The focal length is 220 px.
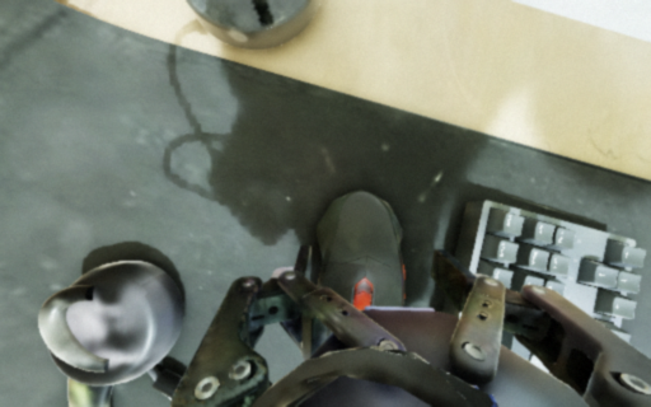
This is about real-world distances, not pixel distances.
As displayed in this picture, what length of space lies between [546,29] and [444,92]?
110mm

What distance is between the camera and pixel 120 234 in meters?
0.181

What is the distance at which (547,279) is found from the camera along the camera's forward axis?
154 millimetres

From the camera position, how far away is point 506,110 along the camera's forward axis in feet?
0.633

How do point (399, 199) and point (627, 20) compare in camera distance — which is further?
point (627, 20)

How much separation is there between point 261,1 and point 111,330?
0.266 meters

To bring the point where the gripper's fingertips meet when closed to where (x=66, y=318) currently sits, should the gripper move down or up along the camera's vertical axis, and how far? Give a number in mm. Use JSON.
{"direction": "down", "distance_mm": 43}

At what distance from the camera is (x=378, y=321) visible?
8.4 cm

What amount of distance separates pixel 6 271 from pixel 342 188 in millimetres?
275

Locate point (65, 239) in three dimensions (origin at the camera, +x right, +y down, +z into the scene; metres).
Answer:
(-0.213, 0.030, 0.179)

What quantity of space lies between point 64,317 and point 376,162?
9.96 inches

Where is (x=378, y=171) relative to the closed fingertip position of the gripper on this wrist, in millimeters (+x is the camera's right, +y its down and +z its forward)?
(12, -64, 19)

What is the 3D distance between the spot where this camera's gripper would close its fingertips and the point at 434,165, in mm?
94

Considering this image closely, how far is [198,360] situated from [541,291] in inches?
5.54

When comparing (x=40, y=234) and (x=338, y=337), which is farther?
(x=40, y=234)

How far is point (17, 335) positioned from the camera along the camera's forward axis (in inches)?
6.86

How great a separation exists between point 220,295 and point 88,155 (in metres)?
0.160

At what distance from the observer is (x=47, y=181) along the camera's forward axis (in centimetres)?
17.6

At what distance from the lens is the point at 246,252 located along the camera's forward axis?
7.18 inches

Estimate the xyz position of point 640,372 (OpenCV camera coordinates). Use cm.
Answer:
(9.3, 5.0, 6.4)

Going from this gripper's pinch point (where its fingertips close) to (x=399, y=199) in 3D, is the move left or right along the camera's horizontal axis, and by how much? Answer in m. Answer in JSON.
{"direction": "right", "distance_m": 0.031}

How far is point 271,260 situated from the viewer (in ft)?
0.599

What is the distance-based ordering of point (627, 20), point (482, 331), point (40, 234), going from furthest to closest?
1. point (627, 20)
2. point (40, 234)
3. point (482, 331)

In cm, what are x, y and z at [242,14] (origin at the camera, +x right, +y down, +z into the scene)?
(-6.5, -14.8, 17.1)

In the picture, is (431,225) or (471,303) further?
(431,225)

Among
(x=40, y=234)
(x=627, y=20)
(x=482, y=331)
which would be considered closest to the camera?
(x=482, y=331)

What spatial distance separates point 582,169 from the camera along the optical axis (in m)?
0.189
